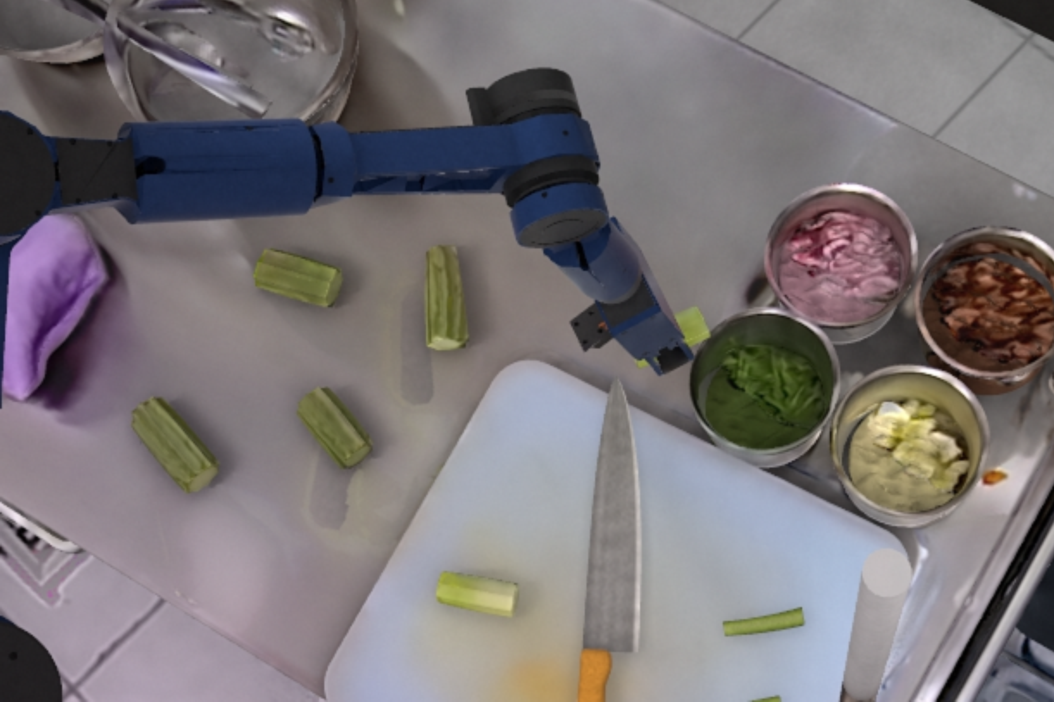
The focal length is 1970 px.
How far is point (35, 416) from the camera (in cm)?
175.4
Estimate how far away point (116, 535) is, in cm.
171.2
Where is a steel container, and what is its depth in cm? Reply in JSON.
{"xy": [894, 221], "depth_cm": 168.8}
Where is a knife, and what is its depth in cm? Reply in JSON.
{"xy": [616, 568], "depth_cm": 163.6}
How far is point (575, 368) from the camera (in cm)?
173.9
